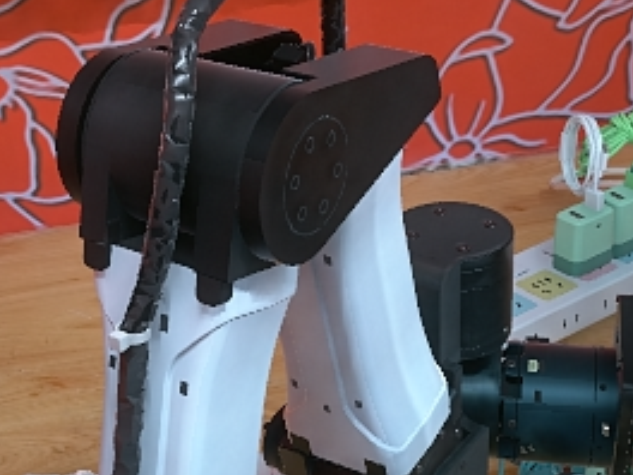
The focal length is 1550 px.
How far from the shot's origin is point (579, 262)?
3.821 ft

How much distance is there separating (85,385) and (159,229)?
2.001 feet

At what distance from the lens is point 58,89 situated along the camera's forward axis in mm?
1317

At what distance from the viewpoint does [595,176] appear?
1.161m

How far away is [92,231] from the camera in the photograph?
55.5cm

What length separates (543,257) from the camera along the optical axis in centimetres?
120.0

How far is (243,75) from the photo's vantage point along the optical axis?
1.769 feet

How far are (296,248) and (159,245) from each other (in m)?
0.049

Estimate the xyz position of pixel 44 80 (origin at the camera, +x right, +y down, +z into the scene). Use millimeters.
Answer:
(-232, -134, 1310)

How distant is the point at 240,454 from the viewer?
1.923 ft

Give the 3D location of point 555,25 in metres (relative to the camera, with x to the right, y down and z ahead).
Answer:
(0.211, -0.190, 1.420)

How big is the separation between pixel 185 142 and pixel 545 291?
2.221ft

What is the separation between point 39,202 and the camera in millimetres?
1356

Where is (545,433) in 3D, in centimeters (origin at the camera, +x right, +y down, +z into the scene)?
(11.1, 9.5, 77.4)

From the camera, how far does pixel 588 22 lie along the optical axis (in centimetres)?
142.9

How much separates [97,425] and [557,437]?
0.400 m
